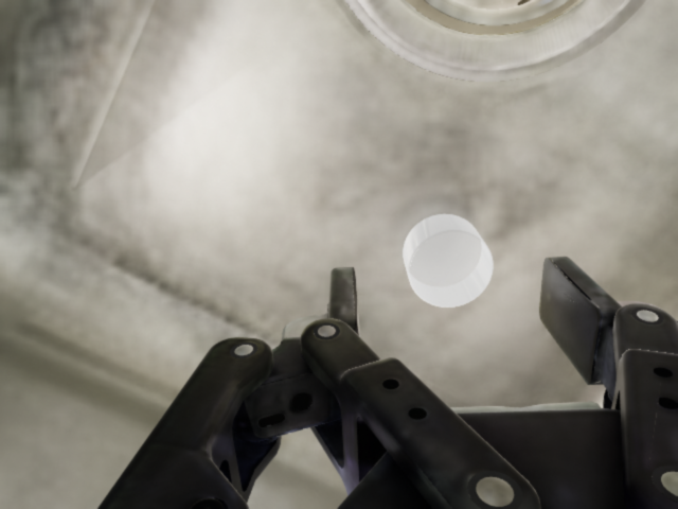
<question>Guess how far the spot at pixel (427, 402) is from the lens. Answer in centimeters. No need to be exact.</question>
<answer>Around 9 cm.</answer>
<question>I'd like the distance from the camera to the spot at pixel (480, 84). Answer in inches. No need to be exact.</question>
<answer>Around 7 in.</answer>
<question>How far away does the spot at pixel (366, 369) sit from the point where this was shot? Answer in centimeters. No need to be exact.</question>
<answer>Around 10 cm.</answer>
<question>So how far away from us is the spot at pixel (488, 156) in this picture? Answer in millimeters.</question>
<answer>Around 190 mm.</answer>
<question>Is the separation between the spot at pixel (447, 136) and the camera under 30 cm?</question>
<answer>Yes.</answer>
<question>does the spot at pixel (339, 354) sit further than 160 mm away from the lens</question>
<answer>No.</answer>
